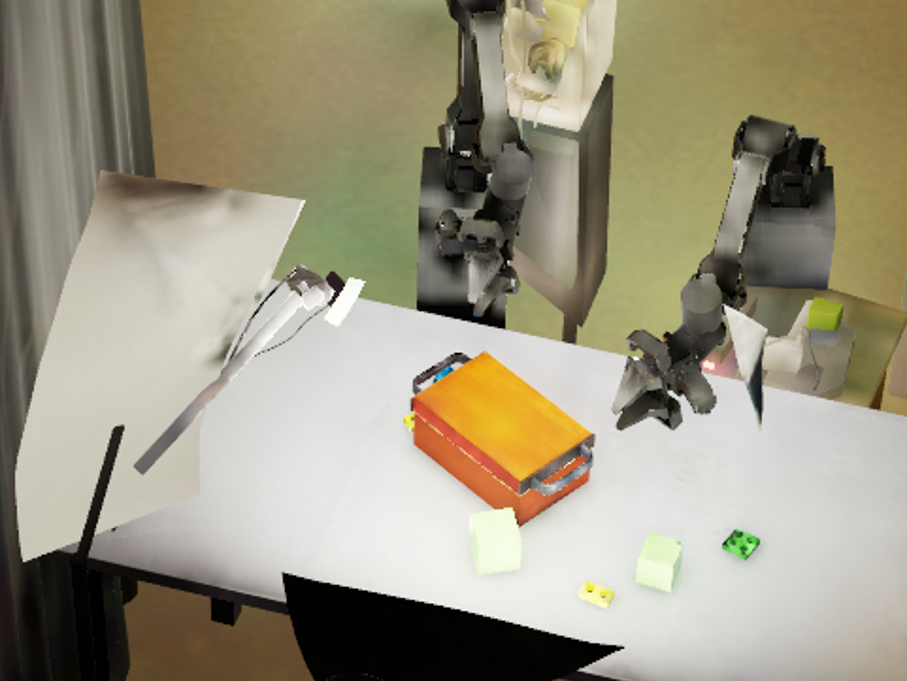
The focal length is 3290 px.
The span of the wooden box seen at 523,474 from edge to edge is 0.5 ft.
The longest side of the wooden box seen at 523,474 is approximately 0.9 ft.
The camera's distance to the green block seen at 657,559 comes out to 14.6 ft.
